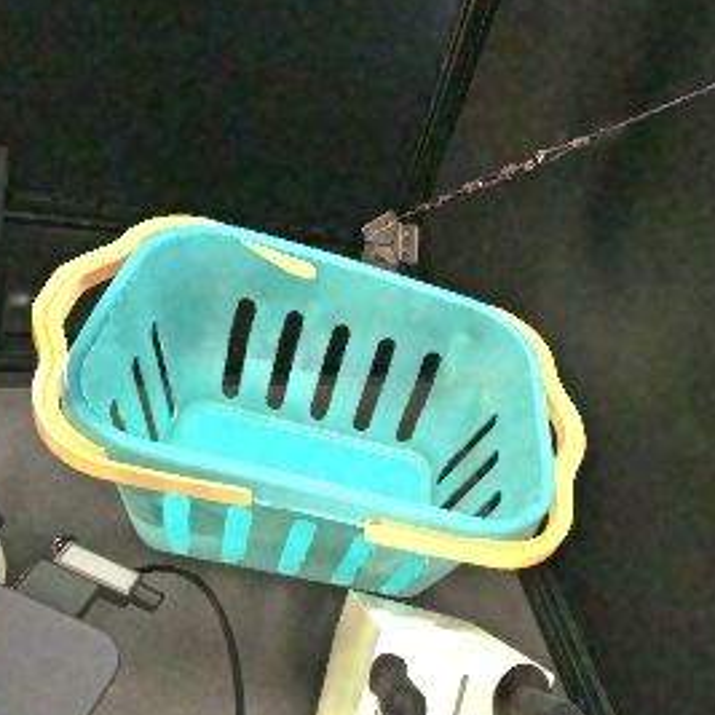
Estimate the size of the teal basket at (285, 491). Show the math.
Real size: about 27.4 cm
Opposite edges: (37, 355), (578, 463)
Size in the image = sqrt((578 - 37)^2 + (463 - 355)^2) = 552 px
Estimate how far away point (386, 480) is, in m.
0.469
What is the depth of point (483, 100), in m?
0.526
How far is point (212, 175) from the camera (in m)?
0.564
